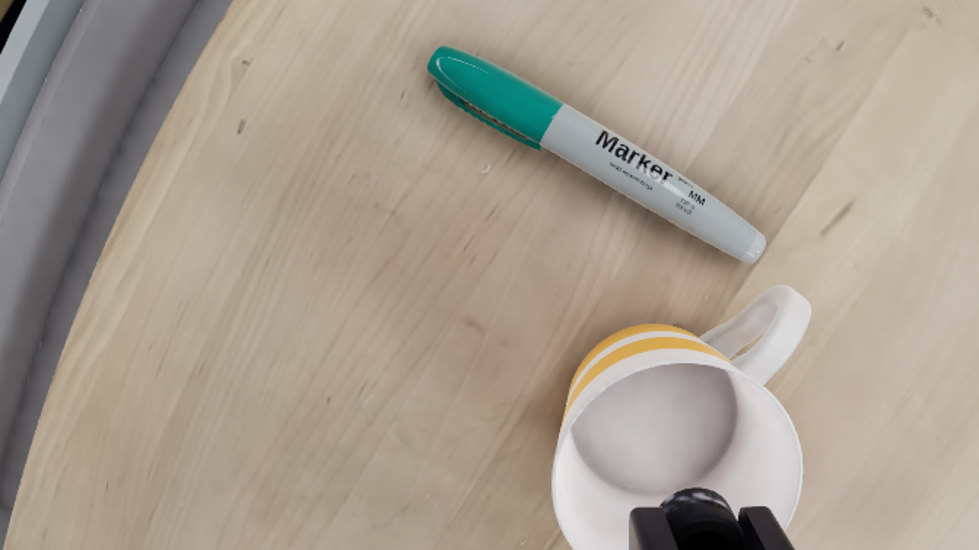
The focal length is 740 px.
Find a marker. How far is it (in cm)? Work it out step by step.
Position in the image: (600, 153)
Endpoints: (550, 122), (762, 249)
Span in the image = sqrt((762 - 550)^2 + (249 - 122)^2) = 247 px
True span ≈ 8.7 cm
Distance from the camera = focal length * true span / span in the image = 740 * 8.7 / 247 = 26.1 cm
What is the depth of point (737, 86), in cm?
26.0
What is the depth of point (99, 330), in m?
0.281
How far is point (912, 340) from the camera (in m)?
0.277
